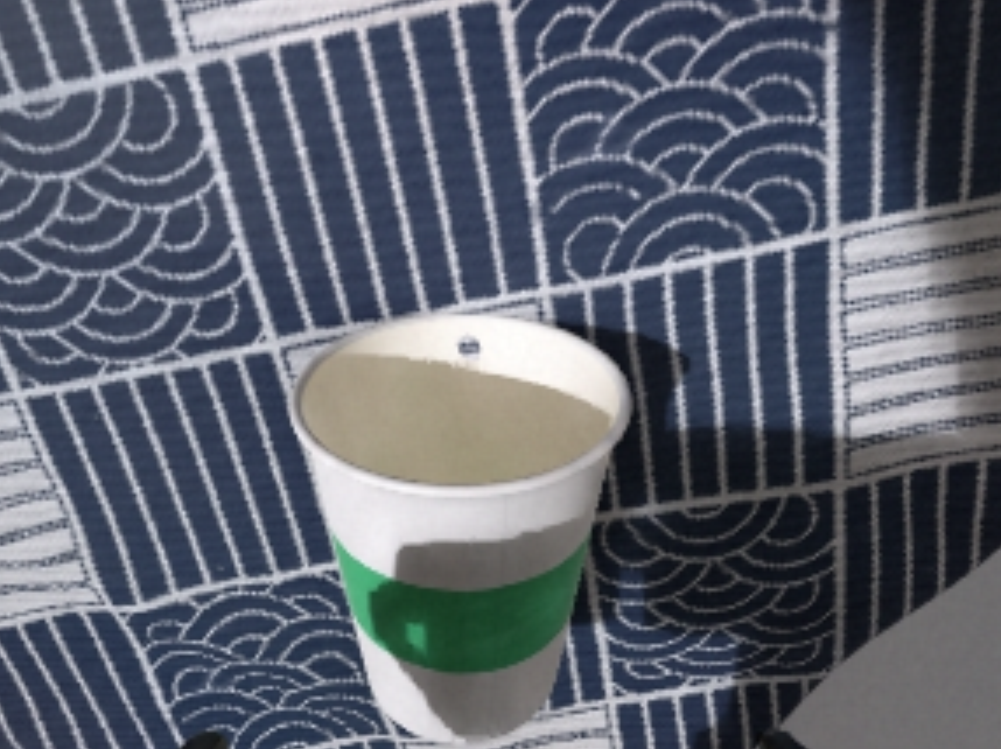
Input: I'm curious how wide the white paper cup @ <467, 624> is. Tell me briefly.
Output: About 0.06 m across.
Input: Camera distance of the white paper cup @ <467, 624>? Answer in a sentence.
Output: It's roughly 0.16 m from the lens.
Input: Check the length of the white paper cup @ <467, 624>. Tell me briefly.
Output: Roughly 0.11 m.
